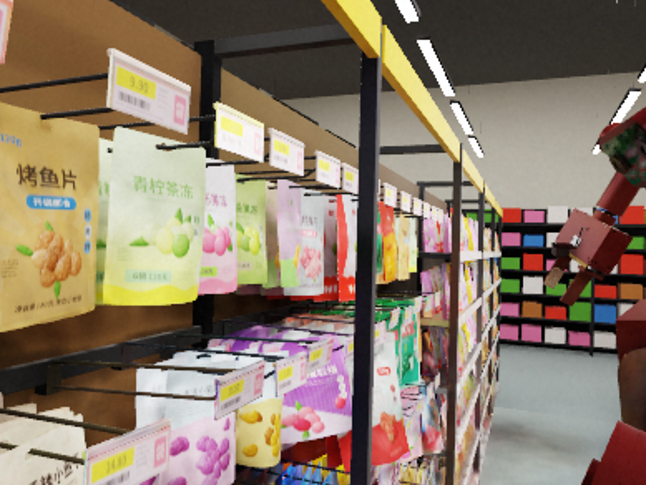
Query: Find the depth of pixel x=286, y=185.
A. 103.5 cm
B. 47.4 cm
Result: A
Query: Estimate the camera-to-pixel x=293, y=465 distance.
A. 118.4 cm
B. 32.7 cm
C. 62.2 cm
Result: A
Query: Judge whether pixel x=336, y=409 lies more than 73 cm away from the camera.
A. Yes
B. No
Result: A
